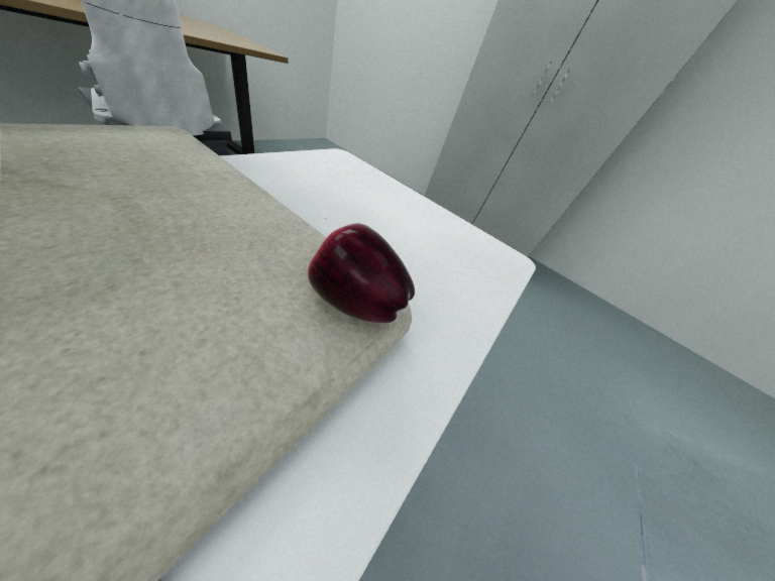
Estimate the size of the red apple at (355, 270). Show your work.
Real size ~ 7.3 cm
Endpoints: (321, 244), (405, 307)
Size in pixels = sqrt((405 - 321)**2 + (307 - 244)**2) = 105 px
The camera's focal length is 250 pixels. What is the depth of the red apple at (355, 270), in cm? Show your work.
Distance = focal length * real size / size in pixels = 250 * 7.3 / 105 = 17.4 cm
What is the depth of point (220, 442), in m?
0.127
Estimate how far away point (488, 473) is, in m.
0.865
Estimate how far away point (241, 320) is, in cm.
17.4
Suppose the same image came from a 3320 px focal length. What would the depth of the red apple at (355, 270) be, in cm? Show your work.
Distance = focal length * real size / size in pixels = 3320 * 7.3 / 105 = 230.8 cm
